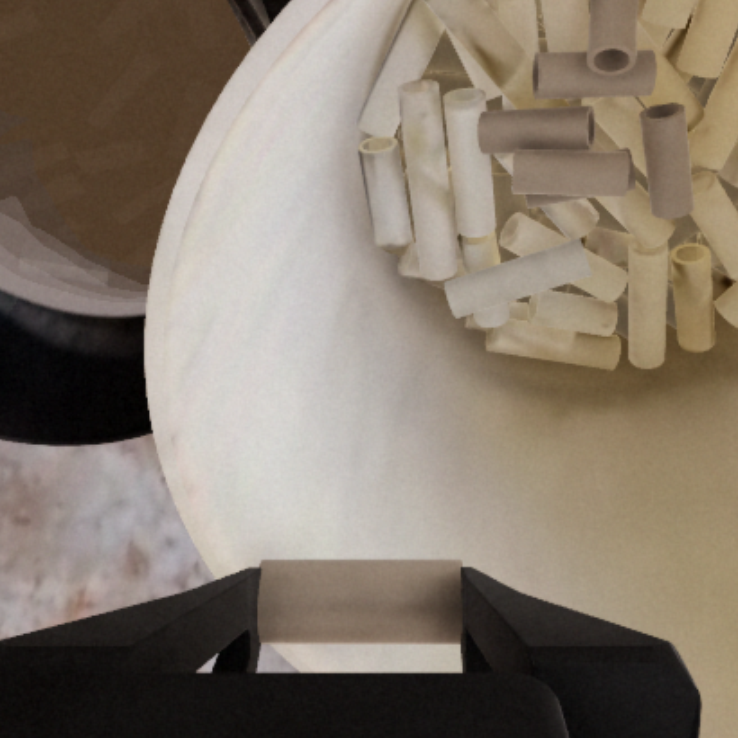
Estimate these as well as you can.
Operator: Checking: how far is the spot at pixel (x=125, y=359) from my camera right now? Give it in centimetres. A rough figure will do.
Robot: ~40 cm
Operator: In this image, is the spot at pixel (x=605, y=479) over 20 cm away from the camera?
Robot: Yes
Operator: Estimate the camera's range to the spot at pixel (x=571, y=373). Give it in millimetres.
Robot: ~409 mm
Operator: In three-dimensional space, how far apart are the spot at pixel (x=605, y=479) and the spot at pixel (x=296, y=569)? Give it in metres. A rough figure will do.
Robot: ~0.21 m
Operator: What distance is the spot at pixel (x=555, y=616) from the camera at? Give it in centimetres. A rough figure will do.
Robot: ~12 cm
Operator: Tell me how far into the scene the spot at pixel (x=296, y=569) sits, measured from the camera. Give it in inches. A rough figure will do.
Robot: ~7 in
